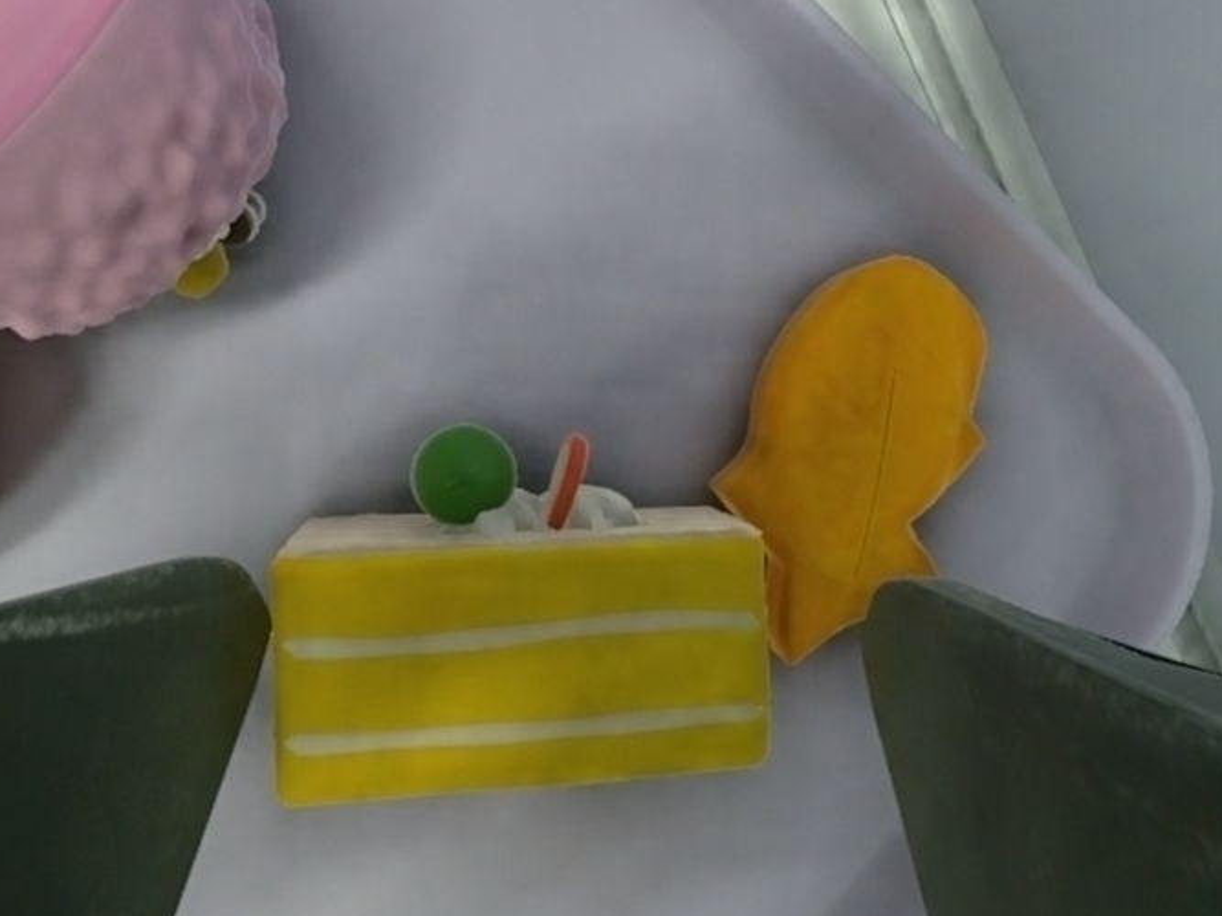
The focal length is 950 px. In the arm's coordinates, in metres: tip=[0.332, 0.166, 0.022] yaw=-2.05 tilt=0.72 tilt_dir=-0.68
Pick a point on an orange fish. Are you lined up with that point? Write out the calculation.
Orange fish: at (851, 369)
Going straight down, the gripper lands at: (542, 523)
Offset right in the picture ≈ 0.045 m
Offset up in the picture ≈ 0.024 m
Picture right, in the arm's axes = (cos(yaw), sin(yaw)) = (cos(-2.05), sin(-2.05)) = (-0.461, -0.887)
Picture up, in the arm's axes = (-sin(yaw), cos(yaw)) = (0.887, -0.461)
Move = offset right * picture right + offset up * picture up = 0.045 * (-0.461, -0.887) + 0.024 * (0.887, -0.461) = (0.001, -0.051) m
Target = tip + move = (0.332, 0.166) + (0.001, -0.051) = (0.333, 0.115) m
Distance to move = sqrt(0.001^2 + (-0.051)^2) = 0.051 m
Lined up (within 0.02 m)? 0.051 >= 0.02, so no
